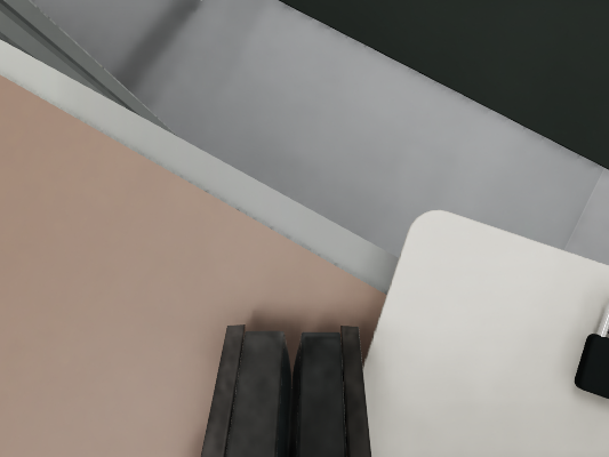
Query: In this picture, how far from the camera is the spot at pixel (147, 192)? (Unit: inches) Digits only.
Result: 6.3
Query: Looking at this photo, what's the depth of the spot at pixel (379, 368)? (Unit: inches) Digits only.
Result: 5.8
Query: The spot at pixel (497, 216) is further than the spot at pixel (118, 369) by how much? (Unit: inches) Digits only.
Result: 29.0
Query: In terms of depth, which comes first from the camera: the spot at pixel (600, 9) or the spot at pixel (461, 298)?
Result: spot at pixel (461, 298)
